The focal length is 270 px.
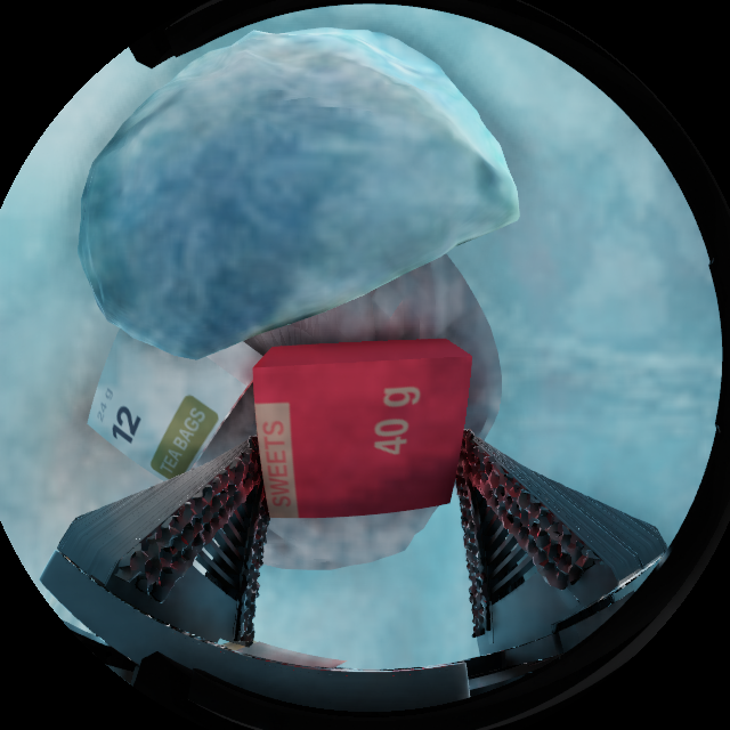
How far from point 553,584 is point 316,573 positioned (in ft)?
0.641

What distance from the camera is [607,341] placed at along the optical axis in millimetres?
74

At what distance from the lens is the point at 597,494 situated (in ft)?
0.222

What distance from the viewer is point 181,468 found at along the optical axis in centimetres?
7.4

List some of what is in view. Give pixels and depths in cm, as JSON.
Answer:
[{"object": "red box", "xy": [339, 416], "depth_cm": 7.4}]

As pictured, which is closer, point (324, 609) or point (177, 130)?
point (177, 130)

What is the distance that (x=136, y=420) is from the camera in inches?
2.61

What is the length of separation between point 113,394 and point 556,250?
0.496 ft

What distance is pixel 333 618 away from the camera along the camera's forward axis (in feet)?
0.406

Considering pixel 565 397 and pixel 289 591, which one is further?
pixel 289 591

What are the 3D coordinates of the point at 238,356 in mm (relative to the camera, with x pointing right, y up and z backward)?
(-40, 3, -80)

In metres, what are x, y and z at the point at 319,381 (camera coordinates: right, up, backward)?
(-0.012, -0.004, -0.071)

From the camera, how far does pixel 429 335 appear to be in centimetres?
9.5

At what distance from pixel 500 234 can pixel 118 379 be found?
0.465 feet

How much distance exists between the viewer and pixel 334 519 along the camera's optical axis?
4.94 inches

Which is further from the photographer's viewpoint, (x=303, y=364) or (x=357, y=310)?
(x=357, y=310)

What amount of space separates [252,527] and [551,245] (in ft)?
0.429

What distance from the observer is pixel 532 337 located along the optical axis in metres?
0.114
